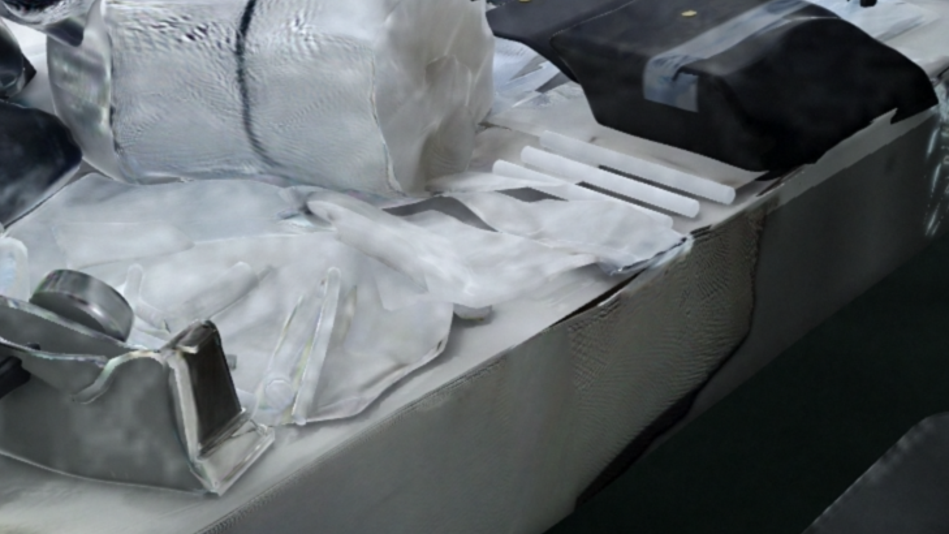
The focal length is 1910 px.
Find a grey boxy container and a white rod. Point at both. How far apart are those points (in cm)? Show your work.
Grey boxy container: pixel (181, 388), depth ≈ 127.7 cm
White rod: pixel (573, 150), depth ≈ 174.2 cm
Difference across the image ≈ 35.3 cm
Depth difference = 174.2 − 127.7 = 46.5 cm
Total distance = √(difference across the image² + depth difference²) = √(35.3² + 46.5²) = 58.4 cm
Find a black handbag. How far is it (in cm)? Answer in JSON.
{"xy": [798, 98], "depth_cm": 170.8}
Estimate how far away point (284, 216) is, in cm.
161.9
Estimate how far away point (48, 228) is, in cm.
163.8
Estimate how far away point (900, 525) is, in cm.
193.2
